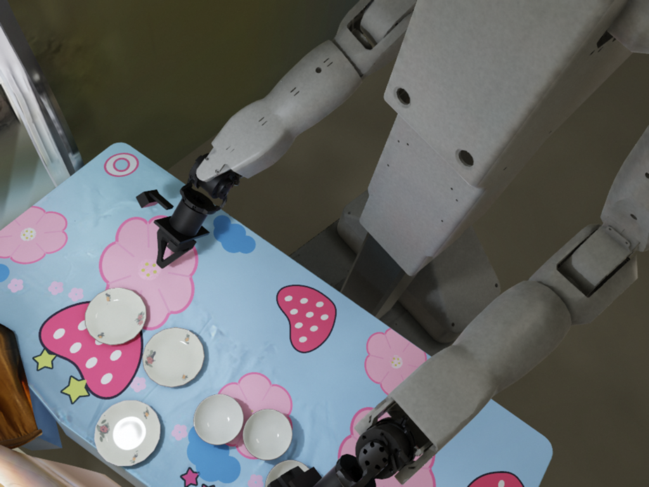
Query: the small white saucer at (x=123, y=429) further than 47 centimeters from cam
Result: yes
Query: From this vantage point, how far off is the spot at (x=167, y=353)? Reply in plain English.
Result: The spot at (x=167, y=353) sits about 119.3 centimeters away.
Query: Find the distance between the large white flowered plate at (x=122, y=323) and the camera. Reply in plain English.
Result: Somewhere near 120.4 centimeters.
